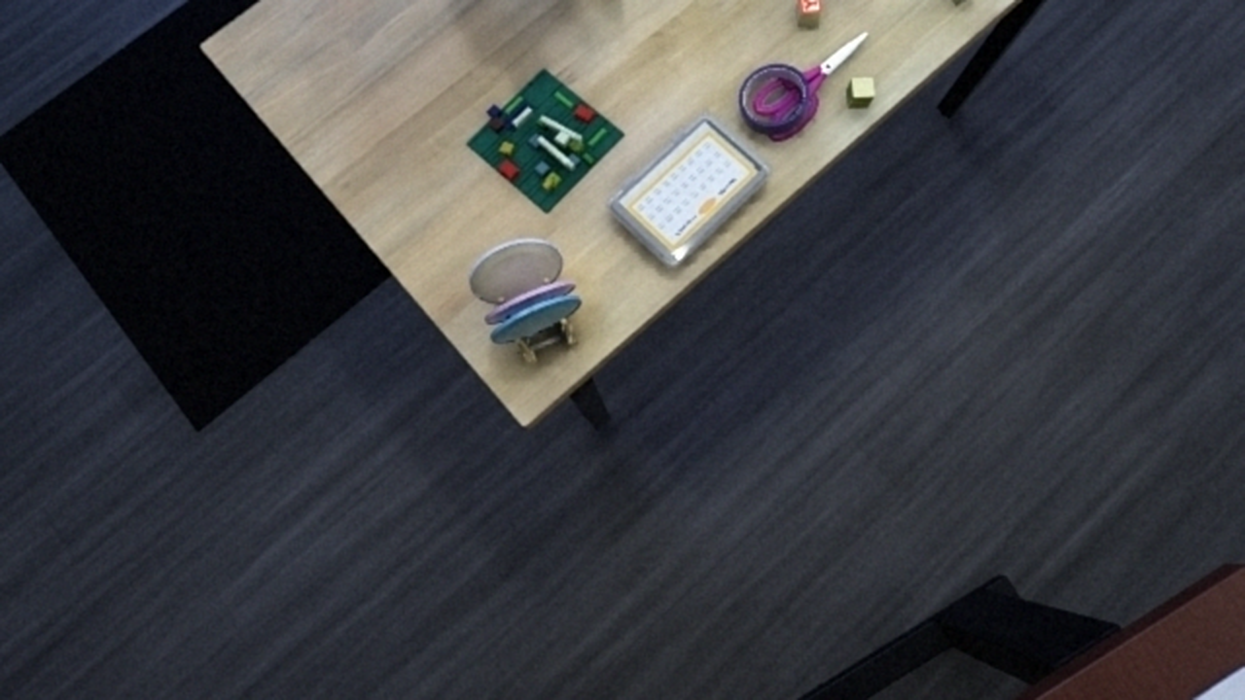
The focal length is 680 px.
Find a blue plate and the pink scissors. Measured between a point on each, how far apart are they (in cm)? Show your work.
Blue plate: pixel (526, 323), depth ~ 80.1 cm
Pink scissors: pixel (779, 109), depth ~ 94.6 cm
Offset across the image ~ 44.7 cm
Depth offset = 94.6 - 80.1 = 14.5 cm
Distance = sqrt(offset across the image**2 + depth offset**2) = sqrt(44.7**2 + 14.5**2) = 47.0 cm
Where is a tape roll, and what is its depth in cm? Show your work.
Position in the image: (784, 127)
Opposite edges: (774, 64), (774, 135)
Size in the image = 135 - 64 = 71 px
Physical size ~ 9.9 cm
Distance = focal length * physical size / size in the image = 680 * 9.9 / 71 = 94.8 cm
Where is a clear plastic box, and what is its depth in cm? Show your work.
Position in the image: (677, 220)
Opposite edges: (637, 236), (740, 137)
Size in the image = sqrt((740 - 637)**2 + (236 - 137)**2) = 143 px
Physical size ~ 19.4 cm
Distance = focal length * physical size / size in the image = 680 * 19.4 / 143 = 92.3 cm
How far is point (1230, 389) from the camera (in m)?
1.73
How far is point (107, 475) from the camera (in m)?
1.79
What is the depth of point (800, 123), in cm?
93.8
